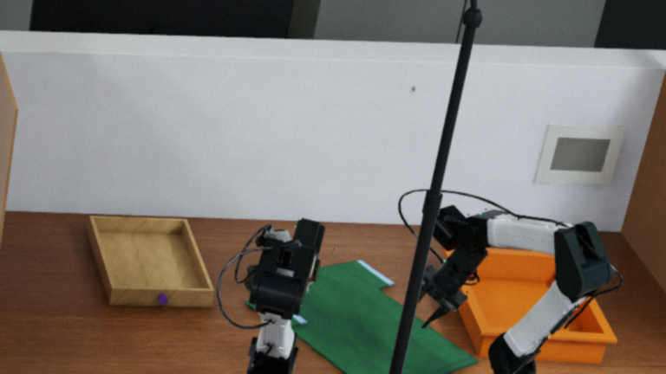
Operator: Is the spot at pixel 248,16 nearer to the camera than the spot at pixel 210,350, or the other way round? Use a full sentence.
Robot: Out of the spot at pixel 210,350 and the spot at pixel 248,16, closest to the camera is the spot at pixel 210,350.
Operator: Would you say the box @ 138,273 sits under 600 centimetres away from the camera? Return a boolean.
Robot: true
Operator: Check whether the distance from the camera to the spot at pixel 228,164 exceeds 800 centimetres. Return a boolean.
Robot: false
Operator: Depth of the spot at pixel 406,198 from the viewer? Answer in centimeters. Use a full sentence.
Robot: Relative to the camera, the spot at pixel 406,198 sits at a depth of 484 centimetres.
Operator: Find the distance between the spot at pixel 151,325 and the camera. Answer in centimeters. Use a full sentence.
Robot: In this image, the depth of the spot at pixel 151,325 is roughly 430 centimetres.
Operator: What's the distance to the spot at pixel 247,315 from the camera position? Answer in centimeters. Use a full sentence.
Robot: The spot at pixel 247,315 is at a depth of 440 centimetres.
